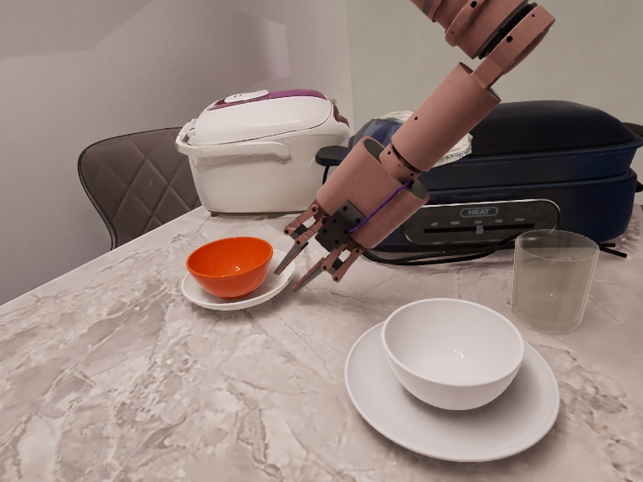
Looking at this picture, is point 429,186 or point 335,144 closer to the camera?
point 429,186

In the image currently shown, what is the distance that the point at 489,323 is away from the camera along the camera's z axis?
0.378 m

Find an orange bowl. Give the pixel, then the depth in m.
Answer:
(234, 261), 0.593 m

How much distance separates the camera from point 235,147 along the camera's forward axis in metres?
0.708

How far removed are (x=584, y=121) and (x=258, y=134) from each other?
497 mm

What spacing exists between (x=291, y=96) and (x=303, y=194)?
179 millimetres

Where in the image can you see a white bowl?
(457, 343)

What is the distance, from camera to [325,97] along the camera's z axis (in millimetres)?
780

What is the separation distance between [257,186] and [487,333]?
1.681ft

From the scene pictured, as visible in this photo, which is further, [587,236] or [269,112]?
[269,112]

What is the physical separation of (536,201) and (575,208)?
0.179 ft

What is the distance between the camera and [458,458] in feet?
0.938

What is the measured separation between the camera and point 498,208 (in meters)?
0.555

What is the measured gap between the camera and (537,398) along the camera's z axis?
33.9cm

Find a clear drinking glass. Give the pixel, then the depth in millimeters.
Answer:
(563,295), 408 millimeters

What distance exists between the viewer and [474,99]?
33.3 cm

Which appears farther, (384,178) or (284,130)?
(284,130)

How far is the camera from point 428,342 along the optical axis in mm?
401

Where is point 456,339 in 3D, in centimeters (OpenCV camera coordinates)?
(13.0, 9.5, 39.8)

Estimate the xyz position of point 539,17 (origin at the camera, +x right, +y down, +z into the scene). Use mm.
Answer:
(157, -162, 300)
